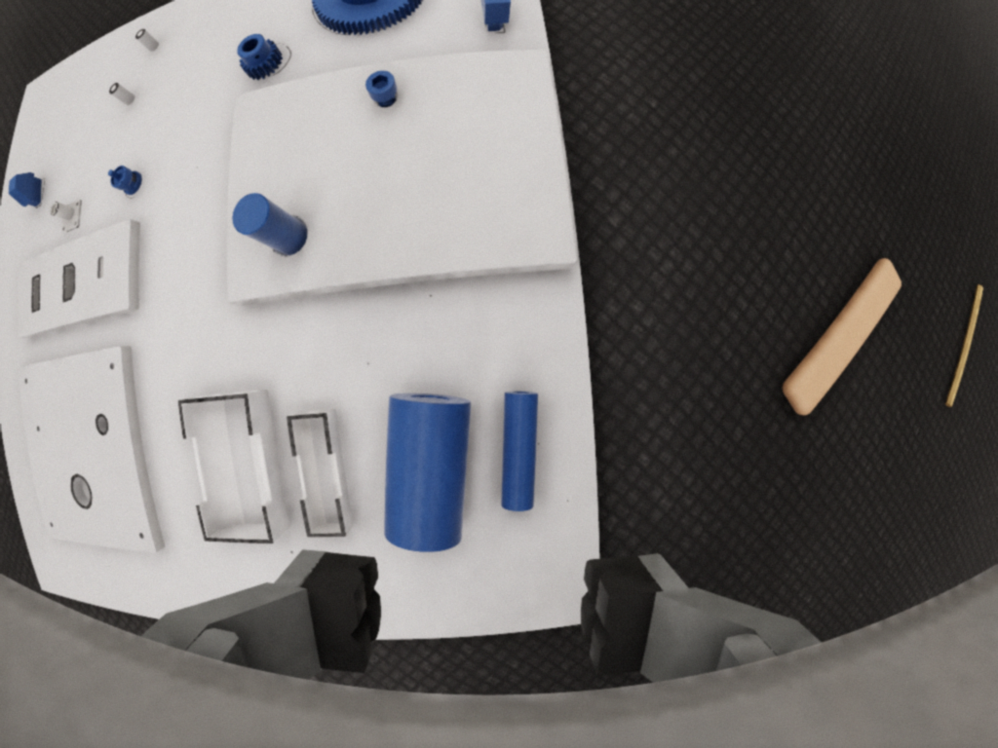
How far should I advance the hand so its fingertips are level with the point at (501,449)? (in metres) 0.109 metres
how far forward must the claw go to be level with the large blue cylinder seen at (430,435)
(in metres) 0.078 metres
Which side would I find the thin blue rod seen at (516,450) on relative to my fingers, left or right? right
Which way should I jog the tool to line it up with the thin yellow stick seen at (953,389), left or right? right
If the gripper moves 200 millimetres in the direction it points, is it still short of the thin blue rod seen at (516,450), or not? no
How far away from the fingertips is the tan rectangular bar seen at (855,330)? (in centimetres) 23.1 centimetres
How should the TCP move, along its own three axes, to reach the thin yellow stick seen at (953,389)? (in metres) right: 0.321 metres / up: 0.024 metres / forward: 0.112 metres
